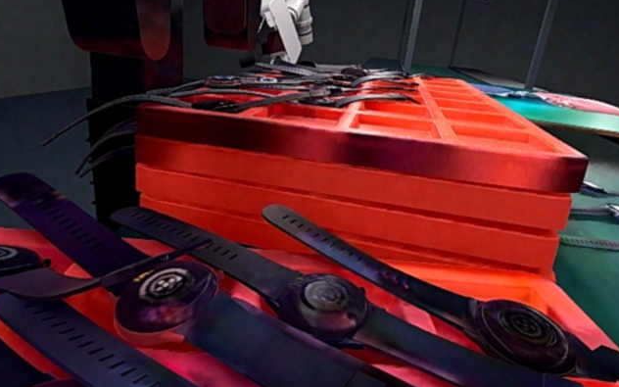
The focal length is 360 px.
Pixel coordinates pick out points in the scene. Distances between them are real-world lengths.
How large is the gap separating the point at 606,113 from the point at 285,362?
1.133m

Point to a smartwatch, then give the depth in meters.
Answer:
(531, 337), 0.161 meters

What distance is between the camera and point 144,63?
62.6 cm

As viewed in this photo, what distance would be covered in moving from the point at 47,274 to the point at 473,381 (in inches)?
6.99

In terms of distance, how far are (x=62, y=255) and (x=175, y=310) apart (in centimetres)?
8.4

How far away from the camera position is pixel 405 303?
178mm

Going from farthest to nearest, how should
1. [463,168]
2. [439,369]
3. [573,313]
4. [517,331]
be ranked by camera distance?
[463,168] → [573,313] → [517,331] → [439,369]

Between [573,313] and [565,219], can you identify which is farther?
[565,219]

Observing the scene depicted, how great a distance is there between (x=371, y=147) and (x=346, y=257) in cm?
9.2

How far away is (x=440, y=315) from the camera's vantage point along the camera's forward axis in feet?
0.564

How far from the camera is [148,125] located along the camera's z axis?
0.939 ft

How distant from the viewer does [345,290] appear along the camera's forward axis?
17.3 cm

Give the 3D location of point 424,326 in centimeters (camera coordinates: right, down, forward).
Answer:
(5.1, 5.7, 16.5)

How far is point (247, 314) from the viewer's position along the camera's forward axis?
0.155 meters

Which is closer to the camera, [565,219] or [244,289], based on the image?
[244,289]

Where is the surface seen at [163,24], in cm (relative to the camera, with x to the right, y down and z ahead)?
(-6.3, -7.3, 15.2)

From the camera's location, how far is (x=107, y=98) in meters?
0.667

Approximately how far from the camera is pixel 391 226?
27.3cm
